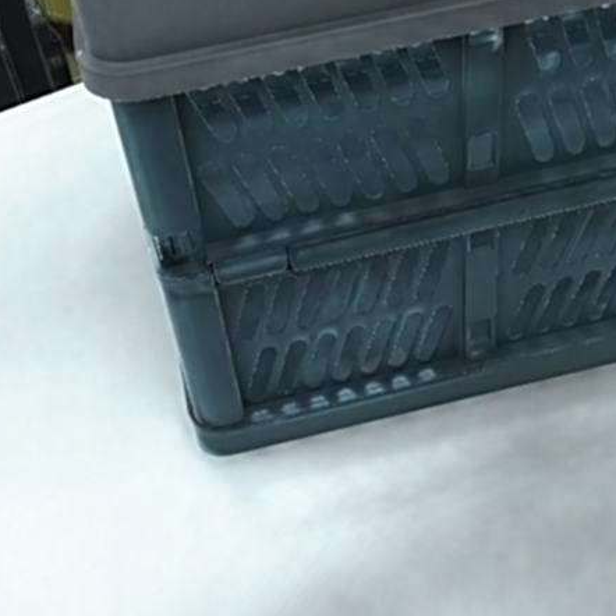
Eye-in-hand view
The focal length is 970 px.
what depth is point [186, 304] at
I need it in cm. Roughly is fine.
38

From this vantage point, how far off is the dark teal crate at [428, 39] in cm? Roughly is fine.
31

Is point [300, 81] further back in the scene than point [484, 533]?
No.

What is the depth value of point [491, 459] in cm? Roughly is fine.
43

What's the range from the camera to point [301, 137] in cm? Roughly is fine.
34

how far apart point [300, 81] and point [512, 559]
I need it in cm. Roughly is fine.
21

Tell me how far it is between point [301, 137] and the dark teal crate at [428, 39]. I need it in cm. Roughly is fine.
6

